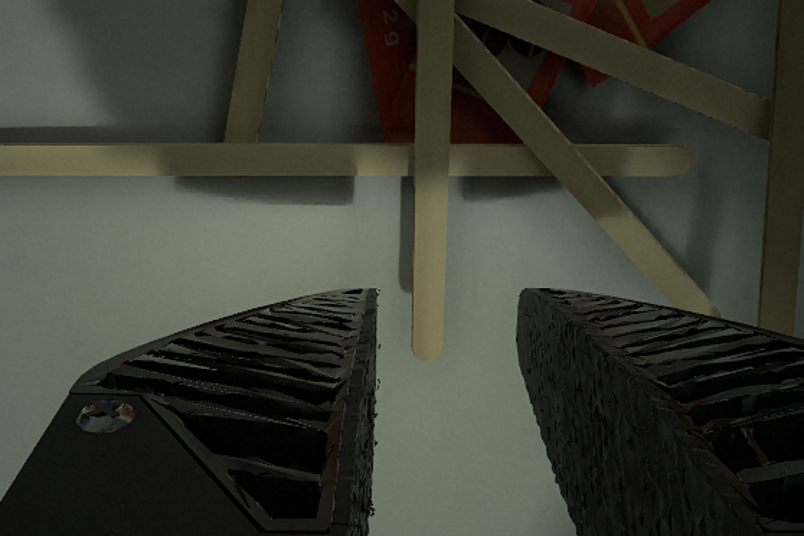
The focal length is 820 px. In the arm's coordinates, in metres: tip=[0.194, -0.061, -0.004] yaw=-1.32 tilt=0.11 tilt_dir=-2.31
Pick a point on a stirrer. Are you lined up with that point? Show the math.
Stirrer: pixel (427, 222)
Going straight down, the gripper lands at: (427, 254)
Error right in the picture ≈ 0.001 m
Error up in the picture ≈ 0.006 m
Picture right, in the arm's axes = (cos(yaw), sin(yaw)) = (cos(-1.32), sin(-1.32)) = (0.248, -0.969)
Picture up, in the arm's axes = (-sin(yaw), cos(yaw)) = (0.969, 0.248)
Move = error right * picture right + error up * picture up = 0.001 * (0.248, -0.969) + 0.006 * (0.969, 0.248) = (0.006, 0.001) m
New position = tip + move = (0.194, -0.061) + (0.006, 0.001) = (0.200, -0.060) m
Length of the move = sqrt(0.006^2 + 0.001^2) = 0.006 m
Lined up (within 0.02 m)? 0.006 < 0.02, so yes
